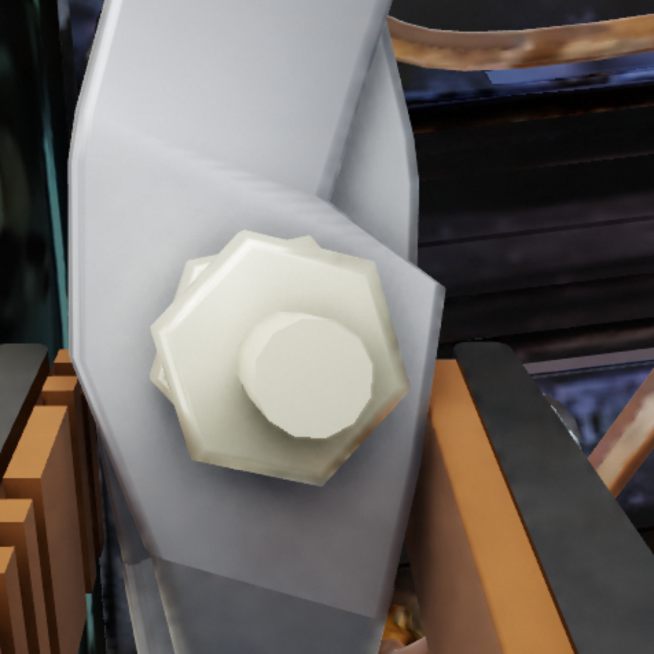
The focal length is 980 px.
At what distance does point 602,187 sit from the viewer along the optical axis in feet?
0.78

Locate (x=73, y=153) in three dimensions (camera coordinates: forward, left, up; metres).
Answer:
(0.057, 0.015, 0.010)

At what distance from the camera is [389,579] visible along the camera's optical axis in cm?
6.2

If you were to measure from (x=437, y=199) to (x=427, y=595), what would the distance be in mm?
179

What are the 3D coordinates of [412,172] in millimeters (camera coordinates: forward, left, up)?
(68, -6, 11)

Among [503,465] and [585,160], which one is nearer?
[503,465]

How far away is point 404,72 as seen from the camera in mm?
238

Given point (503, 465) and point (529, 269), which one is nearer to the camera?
point (503, 465)

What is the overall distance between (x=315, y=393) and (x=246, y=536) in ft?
0.07

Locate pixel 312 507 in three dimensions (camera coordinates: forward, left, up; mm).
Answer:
(60, 1, -11)

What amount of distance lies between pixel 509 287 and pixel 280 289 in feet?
0.62

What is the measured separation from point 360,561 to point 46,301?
0.591 ft

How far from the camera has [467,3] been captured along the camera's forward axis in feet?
0.79

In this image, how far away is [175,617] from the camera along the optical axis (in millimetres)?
60

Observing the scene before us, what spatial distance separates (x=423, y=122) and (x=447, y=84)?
1.4 cm

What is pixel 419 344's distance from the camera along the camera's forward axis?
61mm

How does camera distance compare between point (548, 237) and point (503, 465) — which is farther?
point (548, 237)

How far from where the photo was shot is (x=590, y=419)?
23.8 centimetres

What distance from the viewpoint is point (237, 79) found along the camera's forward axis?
0.194 ft

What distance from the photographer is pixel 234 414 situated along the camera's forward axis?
4.9 centimetres

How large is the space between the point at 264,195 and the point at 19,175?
0.17 meters
